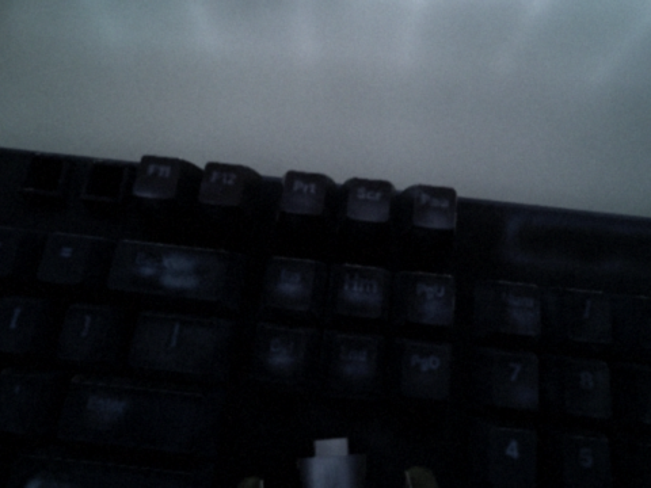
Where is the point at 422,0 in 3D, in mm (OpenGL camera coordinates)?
(41, 103, -176)

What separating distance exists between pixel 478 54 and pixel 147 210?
140 mm

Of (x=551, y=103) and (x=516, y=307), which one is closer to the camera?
(x=516, y=307)

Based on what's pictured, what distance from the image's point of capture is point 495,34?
17.1 centimetres

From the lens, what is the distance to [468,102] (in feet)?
0.534

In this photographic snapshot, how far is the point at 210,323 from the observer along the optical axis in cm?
11.4

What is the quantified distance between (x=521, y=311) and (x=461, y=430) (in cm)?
3.8

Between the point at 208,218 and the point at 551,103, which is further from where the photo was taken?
the point at 551,103

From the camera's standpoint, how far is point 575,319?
0.360 feet

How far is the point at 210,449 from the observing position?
0.112m

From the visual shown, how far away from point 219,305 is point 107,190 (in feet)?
0.198

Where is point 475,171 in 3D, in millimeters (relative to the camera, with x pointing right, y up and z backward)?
(57, 27, -155)

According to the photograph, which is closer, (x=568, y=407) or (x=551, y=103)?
(x=568, y=407)

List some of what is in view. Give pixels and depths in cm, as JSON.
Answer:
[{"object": "black keycap", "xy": [170, 182], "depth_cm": 12.4}]

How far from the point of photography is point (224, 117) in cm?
16.3

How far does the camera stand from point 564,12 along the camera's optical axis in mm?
173

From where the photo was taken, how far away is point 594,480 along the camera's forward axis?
4.04 inches
